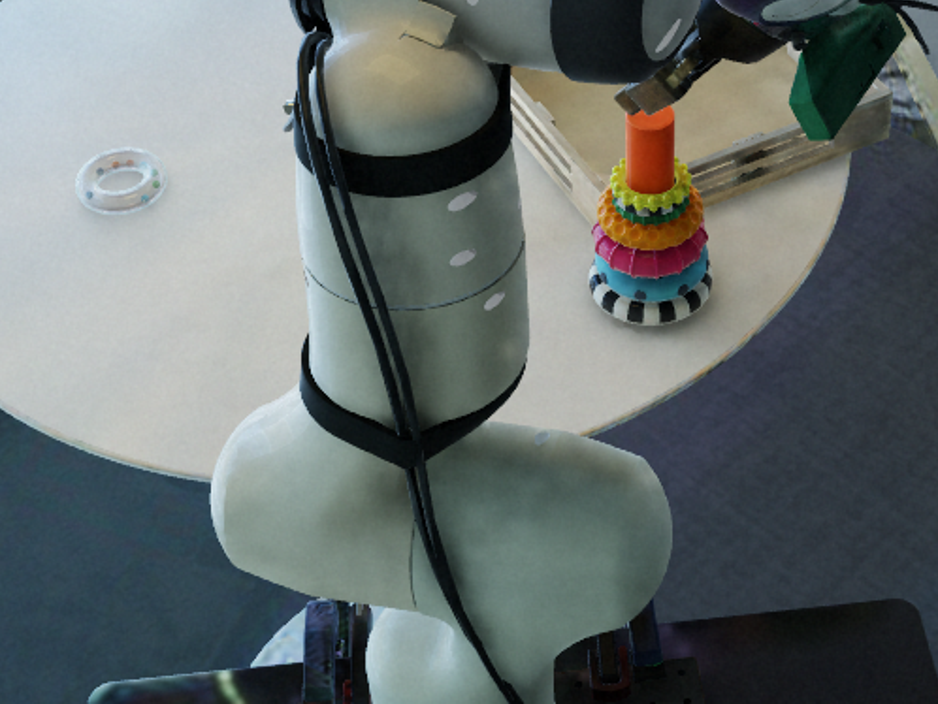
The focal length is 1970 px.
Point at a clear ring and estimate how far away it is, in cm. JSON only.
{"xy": [140, 194], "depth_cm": 178.8}
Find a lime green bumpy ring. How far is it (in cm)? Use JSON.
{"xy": [643, 198], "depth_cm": 159.3}
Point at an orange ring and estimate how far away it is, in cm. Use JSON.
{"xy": [620, 234], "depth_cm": 161.3}
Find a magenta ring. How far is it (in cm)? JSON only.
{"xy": [673, 262], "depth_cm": 162.0}
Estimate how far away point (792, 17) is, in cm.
130.4
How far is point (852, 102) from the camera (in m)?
1.434
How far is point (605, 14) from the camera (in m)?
0.875
